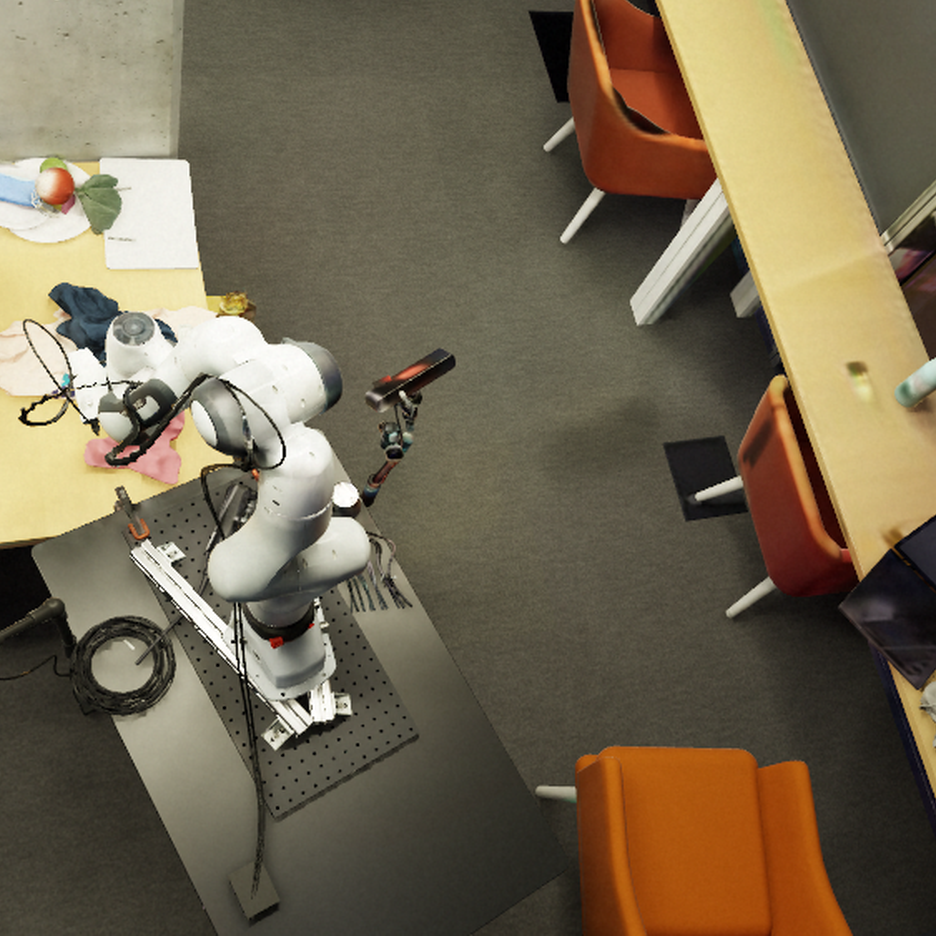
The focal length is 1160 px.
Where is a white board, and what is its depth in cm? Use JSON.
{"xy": [163, 243], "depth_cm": 266.0}
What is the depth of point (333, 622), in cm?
222.6
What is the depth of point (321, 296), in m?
3.58
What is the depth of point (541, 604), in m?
3.37
